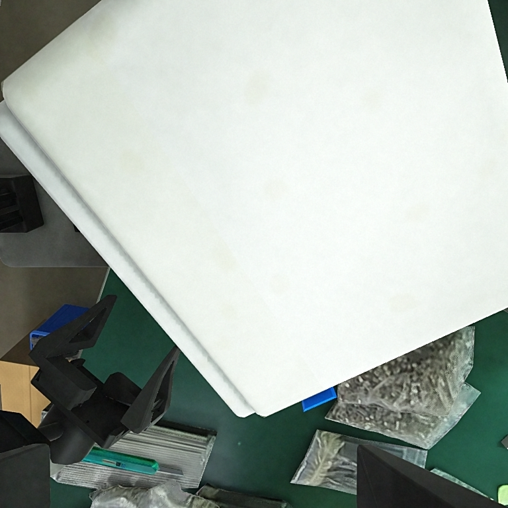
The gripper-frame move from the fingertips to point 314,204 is 3.4 centimeters to the right, 6.4 centimeters up and 5.6 centimeters forward.
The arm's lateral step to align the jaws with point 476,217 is 9.9 centimeters to the right.
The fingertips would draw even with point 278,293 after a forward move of 6.9 centimeters.
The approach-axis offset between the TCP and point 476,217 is 5.9 centimeters.
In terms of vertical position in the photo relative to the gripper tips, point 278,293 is further up.
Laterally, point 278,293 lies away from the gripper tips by 2.1 centimeters to the right.
